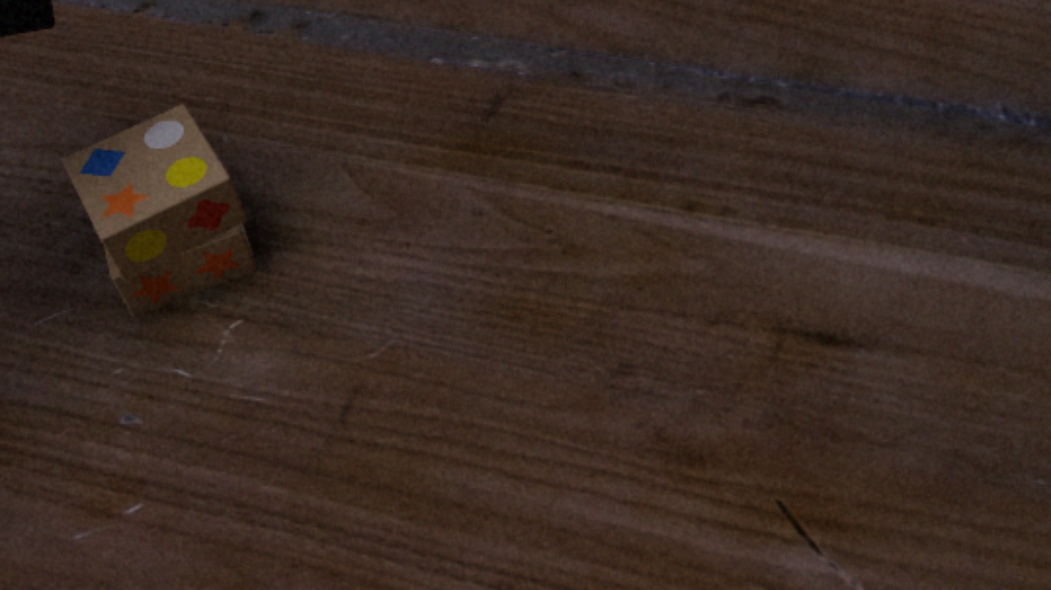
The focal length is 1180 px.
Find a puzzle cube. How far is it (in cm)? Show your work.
Pixel: (165, 249)
Opposite edges: (129, 129), (198, 292)
Apparent size = sqrt((198 - 129)^2 + (292 - 129)^2) = 177 px
Actual size ≈ 6.8 cm
Depth = focal length * actual size / apparent size = 1180 * 6.8 / 177 = 45.3 cm
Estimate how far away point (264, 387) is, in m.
0.427
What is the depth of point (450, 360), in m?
0.429
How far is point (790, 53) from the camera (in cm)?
52.9
